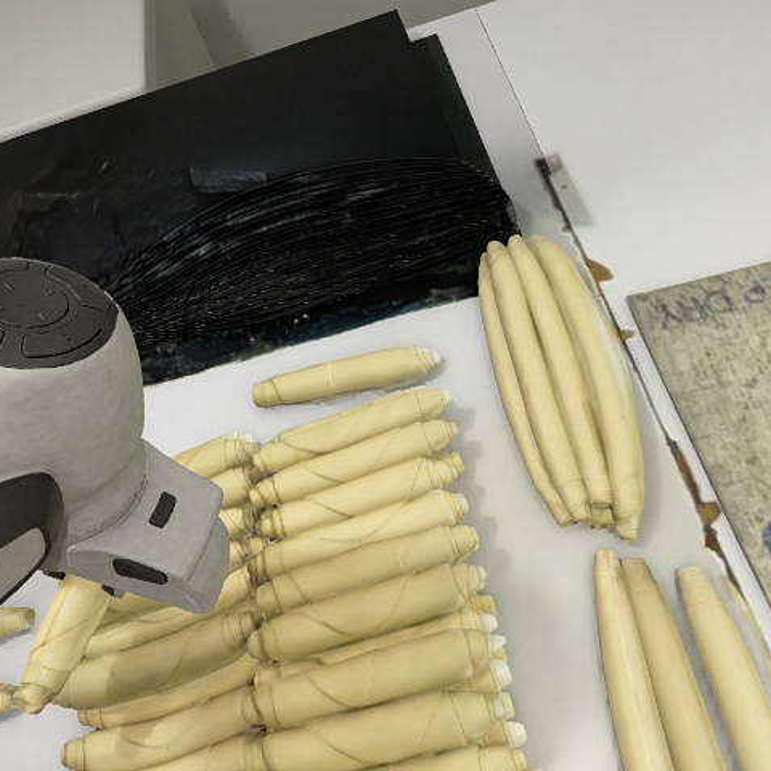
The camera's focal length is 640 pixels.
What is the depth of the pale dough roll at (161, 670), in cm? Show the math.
Physical span ~ 4.1 cm
Edges: (151, 641), (168, 690)
Span in the image = sqrt((168 - 151)**2 + (690 - 641)**2) = 52 px
Distance = focal length * physical span / span in the image = 640 * 4.1 / 52 = 50.5 cm
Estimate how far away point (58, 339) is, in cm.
24.9
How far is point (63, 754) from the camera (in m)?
0.52
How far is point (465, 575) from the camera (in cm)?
47.9
